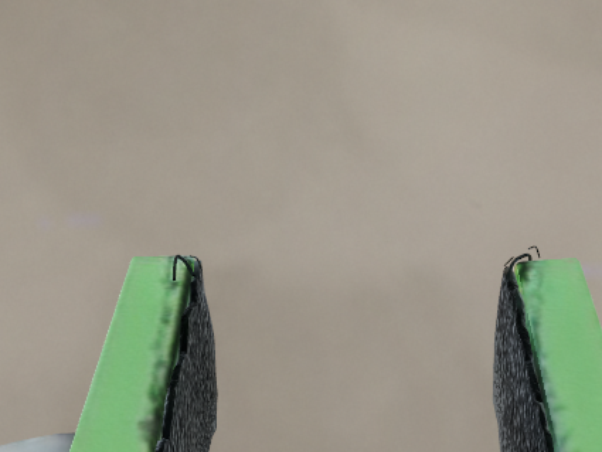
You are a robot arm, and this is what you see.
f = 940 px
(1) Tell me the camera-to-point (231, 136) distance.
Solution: Close to 9.1 in.
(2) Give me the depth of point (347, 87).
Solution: Around 9.1 in.
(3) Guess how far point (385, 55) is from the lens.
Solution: Close to 9.1 in.
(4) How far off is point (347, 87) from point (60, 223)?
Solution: They're about 3.1 in apart.
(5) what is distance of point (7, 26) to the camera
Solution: 9.3 in, roughly.
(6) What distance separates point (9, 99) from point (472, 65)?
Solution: About 4.5 in, straight-line.
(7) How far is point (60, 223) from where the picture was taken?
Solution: 9.2 in.
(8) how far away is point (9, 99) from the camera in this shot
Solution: Roughly 9.3 in.
